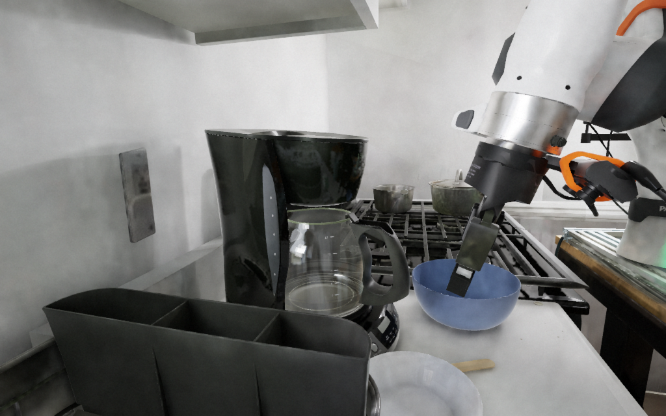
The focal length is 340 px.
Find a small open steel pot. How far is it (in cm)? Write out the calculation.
Location: (390, 196)
Edge pixels: (374, 198), (412, 198)
Apparent size = 412 - 374 = 38 px
Physical size ~ 13.4 cm
Distance from the camera = focal length * physical size / apparent size = 340 * 13.4 / 38 = 119.9 cm
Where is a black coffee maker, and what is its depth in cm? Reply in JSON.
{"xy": [255, 275], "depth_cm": 48.6}
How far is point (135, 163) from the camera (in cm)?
48.7
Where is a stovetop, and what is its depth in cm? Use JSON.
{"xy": [539, 281], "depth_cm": 62.9}
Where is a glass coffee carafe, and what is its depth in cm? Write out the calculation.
Location: (341, 258)
Edge pixels: (289, 261), (407, 264)
Apparent size = sqrt((407 - 289)**2 + (264 - 261)**2) = 118 px
Physical size ~ 15.6 cm
Distance from the camera = focal length * physical size / apparent size = 340 * 15.6 / 118 = 44.9 cm
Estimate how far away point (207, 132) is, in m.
0.44
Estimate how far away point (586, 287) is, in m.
0.61
